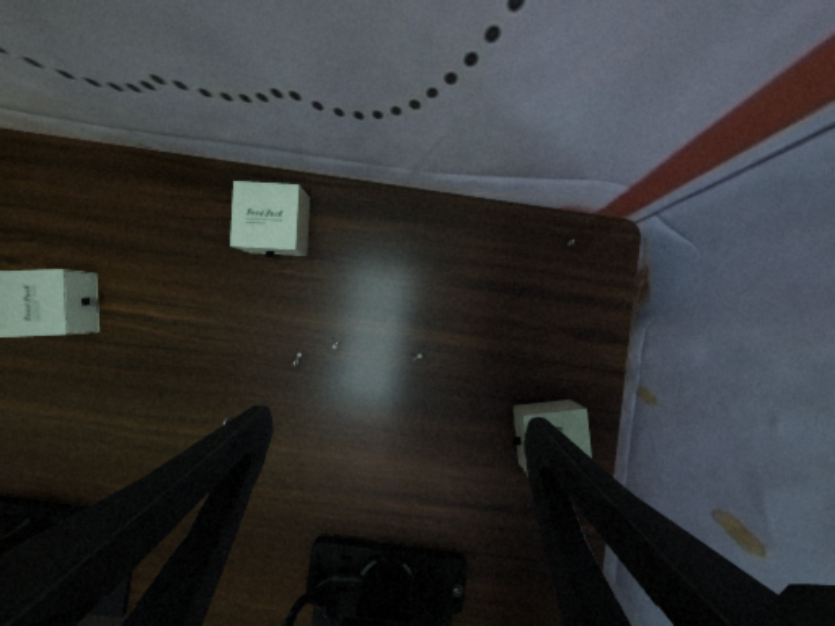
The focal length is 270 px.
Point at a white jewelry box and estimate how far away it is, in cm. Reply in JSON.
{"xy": [38, 308], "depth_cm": 31.1}
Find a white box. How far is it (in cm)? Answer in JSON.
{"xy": [260, 209], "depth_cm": 31.5}
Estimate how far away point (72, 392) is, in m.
0.34
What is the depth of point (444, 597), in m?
0.34
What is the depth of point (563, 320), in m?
0.36
